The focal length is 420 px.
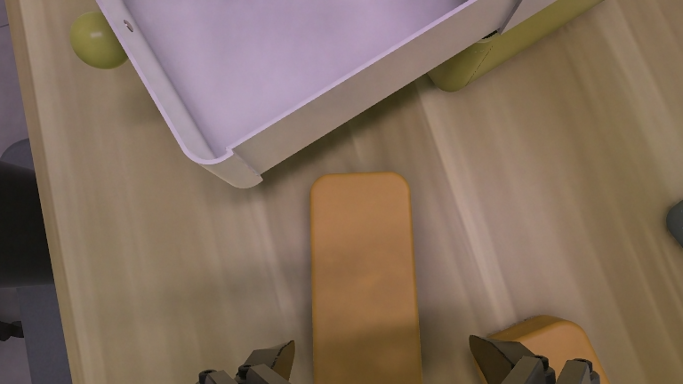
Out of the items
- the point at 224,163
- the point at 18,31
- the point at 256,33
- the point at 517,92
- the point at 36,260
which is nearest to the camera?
the point at 224,163

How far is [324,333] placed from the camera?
0.262 metres

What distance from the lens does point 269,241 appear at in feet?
1.004

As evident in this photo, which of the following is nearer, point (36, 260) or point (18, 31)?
point (18, 31)

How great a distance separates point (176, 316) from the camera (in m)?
0.299

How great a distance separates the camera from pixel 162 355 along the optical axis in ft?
0.968

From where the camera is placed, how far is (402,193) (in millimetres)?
275

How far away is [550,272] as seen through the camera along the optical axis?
0.971ft

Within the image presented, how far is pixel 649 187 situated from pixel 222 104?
0.300 m

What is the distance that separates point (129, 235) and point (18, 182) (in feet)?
0.570

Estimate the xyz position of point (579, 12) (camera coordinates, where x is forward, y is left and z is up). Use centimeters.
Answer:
(31.7, -17.9, 13.5)

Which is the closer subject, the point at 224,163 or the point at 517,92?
the point at 224,163

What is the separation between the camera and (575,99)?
1.037 ft

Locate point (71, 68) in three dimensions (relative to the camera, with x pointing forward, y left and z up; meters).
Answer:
(0.334, 0.213, 0.098)

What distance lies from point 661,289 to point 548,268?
0.077 m

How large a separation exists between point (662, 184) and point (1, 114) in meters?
1.418

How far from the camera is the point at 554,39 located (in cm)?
32.4
